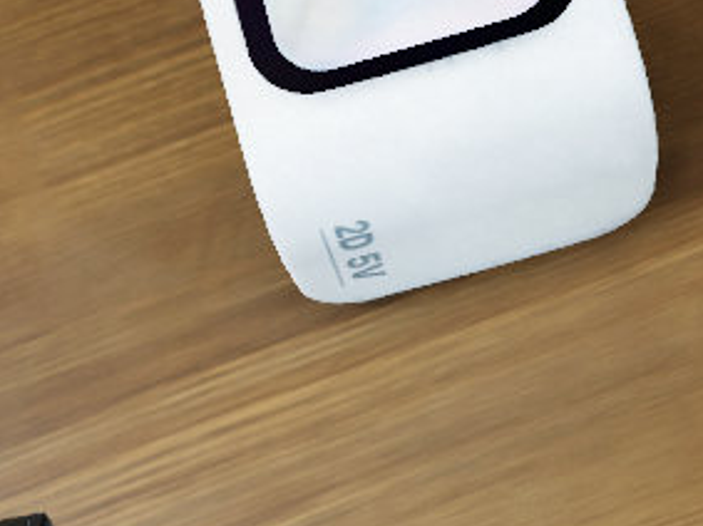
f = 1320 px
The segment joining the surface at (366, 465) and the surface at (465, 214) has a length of 65 millimetres.
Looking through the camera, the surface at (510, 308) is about 321 millimetres away.
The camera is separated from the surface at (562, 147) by 283 millimetres.
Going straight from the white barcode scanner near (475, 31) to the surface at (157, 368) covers 119 millimetres.
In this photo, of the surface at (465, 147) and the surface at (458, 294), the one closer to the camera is the surface at (465, 147).
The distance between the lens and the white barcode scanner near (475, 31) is 278 millimetres.
